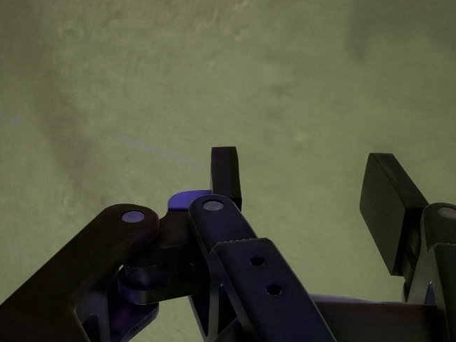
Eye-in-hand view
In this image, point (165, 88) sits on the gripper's left.
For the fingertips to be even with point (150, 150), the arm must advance 146 millimetres.
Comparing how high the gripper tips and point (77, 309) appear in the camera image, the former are higher.
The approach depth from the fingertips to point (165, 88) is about 135 millimetres.
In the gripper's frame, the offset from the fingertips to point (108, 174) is 101 millimetres to the left, 82 millimetres down and 176 millimetres forward.
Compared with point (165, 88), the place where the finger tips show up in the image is lower.
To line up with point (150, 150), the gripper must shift left.
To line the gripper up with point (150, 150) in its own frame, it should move 67 millimetres to the left and 52 millimetres down.
